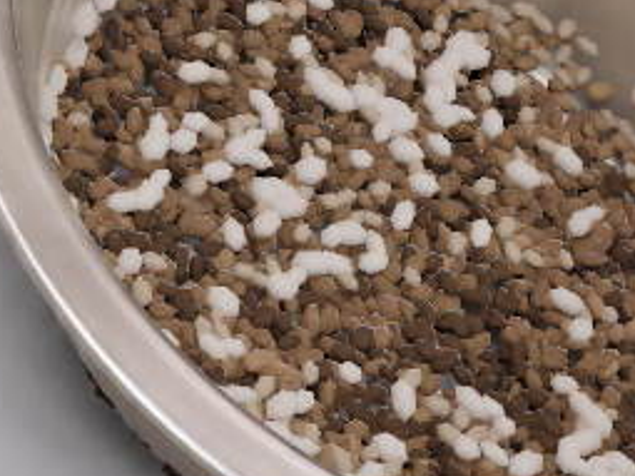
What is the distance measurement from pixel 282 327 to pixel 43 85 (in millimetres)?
38

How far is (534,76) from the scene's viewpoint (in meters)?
0.576

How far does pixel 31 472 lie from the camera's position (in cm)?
52.0

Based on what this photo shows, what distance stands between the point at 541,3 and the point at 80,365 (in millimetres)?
81

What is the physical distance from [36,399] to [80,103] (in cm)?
3.8

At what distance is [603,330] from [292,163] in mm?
41

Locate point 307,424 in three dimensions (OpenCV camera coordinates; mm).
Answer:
(-1, 21, 534)

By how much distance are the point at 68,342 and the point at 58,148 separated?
2.4cm

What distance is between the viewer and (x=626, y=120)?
0.573 metres

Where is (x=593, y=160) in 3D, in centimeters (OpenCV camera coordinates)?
(3.3, -0.9, 57.4)

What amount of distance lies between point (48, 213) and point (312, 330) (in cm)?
6.4

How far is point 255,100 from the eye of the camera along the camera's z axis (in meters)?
0.553

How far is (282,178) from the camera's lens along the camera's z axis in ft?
1.808

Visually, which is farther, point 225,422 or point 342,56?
point 342,56

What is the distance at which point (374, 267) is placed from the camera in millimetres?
547

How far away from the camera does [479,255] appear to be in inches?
21.90

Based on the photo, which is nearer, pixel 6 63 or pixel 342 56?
pixel 6 63

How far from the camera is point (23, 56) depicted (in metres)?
0.508

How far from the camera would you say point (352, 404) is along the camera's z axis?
0.538 meters

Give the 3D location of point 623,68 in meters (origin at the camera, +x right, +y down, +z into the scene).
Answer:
(0.037, -0.020, 0.573)
